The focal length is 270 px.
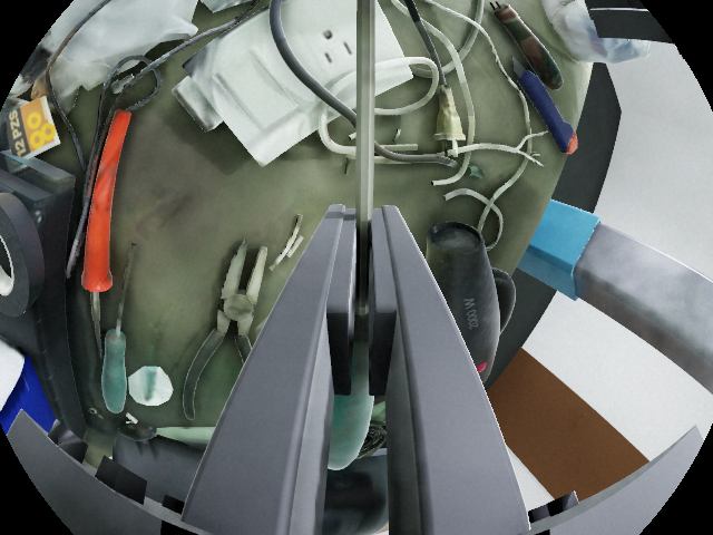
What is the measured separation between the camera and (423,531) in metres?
0.012

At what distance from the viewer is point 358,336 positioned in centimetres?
6.9

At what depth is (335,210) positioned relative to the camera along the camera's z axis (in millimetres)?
65

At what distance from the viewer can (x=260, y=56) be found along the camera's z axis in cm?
11.1

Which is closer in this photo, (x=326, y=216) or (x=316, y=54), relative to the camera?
(x=326, y=216)

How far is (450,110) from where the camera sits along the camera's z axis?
191 mm

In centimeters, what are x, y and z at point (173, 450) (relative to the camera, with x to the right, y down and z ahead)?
(-23.6, 23.6, 23.0)

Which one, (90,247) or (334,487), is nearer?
(90,247)

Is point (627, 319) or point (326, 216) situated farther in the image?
point (627, 319)

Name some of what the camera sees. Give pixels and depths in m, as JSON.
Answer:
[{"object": "pliers", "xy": [242, 313], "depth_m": 0.201}, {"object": "red-orange tool handle", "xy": [95, 239], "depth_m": 0.123}, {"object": "dark gray cord", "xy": [451, 120], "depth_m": 0.194}]

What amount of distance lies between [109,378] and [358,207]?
0.273 metres

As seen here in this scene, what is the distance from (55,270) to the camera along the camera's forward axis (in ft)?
0.366

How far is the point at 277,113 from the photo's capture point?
0.435 ft

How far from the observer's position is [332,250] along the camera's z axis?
47mm

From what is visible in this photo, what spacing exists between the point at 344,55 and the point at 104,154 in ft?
0.556

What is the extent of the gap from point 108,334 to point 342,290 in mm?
247

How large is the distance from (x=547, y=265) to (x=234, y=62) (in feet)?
1.814

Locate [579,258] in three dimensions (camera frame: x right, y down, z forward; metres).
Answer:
(0.402, -0.017, 0.365)
